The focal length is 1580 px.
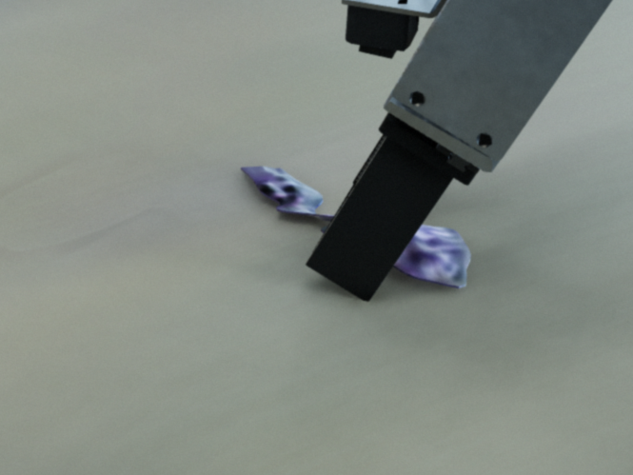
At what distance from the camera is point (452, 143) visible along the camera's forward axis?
1.766ft

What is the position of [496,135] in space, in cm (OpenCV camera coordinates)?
(6.0, -3.4, 53.3)

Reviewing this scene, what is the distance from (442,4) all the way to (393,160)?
59 millimetres

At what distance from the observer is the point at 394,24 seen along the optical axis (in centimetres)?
58.8

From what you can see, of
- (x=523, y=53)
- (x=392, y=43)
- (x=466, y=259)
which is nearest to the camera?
(x=523, y=53)

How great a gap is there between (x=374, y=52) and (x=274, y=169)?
119 millimetres

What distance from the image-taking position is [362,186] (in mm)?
591

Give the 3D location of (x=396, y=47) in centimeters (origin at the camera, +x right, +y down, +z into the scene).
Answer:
(3.0, -7.1, 59.2)

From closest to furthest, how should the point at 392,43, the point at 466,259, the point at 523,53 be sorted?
the point at 523,53 → the point at 392,43 → the point at 466,259

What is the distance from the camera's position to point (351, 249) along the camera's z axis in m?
0.607

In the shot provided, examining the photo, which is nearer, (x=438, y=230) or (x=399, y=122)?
(x=399, y=122)

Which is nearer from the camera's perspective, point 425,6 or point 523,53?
point 523,53

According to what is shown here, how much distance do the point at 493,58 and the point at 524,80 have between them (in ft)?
0.041

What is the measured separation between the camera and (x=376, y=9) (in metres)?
0.586

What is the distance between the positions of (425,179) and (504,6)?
92 millimetres

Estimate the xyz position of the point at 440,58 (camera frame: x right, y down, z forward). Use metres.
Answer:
(0.041, -0.059, 0.525)

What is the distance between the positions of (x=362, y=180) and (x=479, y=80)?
0.081 meters

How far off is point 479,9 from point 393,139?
2.52 inches

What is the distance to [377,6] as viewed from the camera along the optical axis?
0.585 metres

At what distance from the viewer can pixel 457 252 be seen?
64.6 centimetres

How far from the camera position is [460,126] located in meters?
0.535

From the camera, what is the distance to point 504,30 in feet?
1.687

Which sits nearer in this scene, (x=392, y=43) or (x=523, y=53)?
(x=523, y=53)
